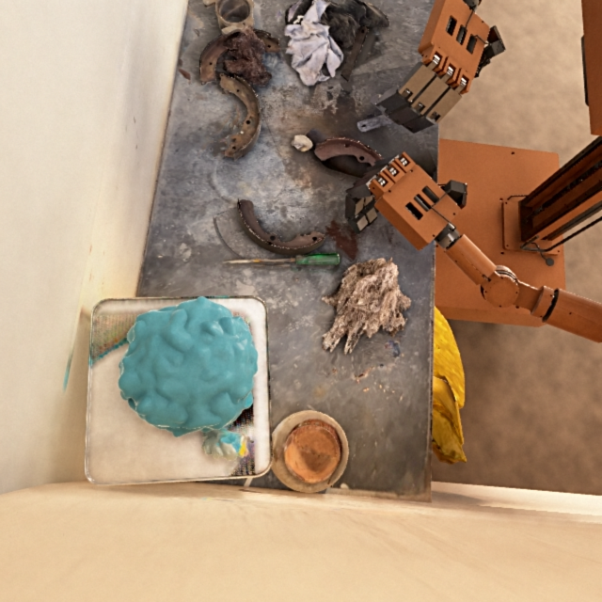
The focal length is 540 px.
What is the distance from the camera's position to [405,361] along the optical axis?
1.128m

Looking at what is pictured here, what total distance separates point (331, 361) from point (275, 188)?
1.296 ft

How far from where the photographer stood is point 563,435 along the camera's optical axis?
6.413 ft

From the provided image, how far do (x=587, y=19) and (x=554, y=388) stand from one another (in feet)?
4.409

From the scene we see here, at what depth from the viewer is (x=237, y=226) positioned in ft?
3.791

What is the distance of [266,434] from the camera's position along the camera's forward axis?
738 mm

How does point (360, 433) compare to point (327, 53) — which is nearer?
point (360, 433)

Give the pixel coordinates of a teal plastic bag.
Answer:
(201, 365)

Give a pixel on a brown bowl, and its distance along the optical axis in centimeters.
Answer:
(306,456), 95.2 centimeters

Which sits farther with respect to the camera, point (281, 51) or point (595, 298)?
point (595, 298)

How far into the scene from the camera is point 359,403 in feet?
3.594

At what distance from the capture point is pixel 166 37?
1.074m

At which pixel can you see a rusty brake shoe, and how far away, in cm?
(209, 52), 122.4 cm

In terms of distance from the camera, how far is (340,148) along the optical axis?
1.203 metres

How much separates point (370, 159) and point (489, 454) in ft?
3.989

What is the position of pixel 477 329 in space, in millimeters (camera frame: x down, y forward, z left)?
(106, 2012, -652)

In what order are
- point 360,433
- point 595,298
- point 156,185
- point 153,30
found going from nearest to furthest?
1. point 153,30
2. point 360,433
3. point 156,185
4. point 595,298

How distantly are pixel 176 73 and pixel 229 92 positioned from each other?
0.126 metres

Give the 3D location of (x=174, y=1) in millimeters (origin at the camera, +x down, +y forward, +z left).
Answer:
(-613, 1114, 259)

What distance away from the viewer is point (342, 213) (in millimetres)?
1190
